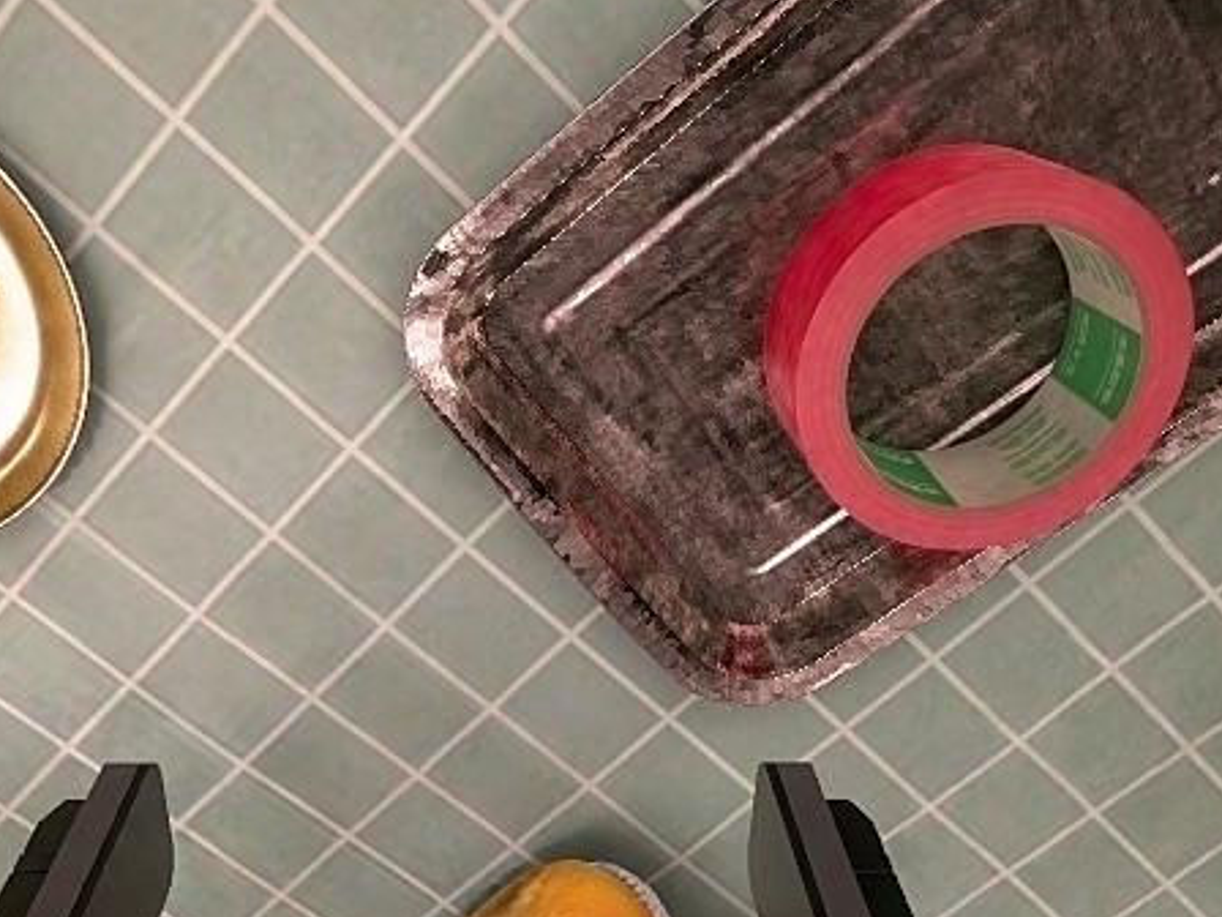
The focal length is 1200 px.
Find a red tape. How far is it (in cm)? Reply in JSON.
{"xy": [1133, 361], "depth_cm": 31.2}
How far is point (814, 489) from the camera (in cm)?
37.2
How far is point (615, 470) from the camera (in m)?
0.370
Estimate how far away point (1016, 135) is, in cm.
32.5
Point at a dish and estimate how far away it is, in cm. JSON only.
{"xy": [9, 402], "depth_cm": 35.8}
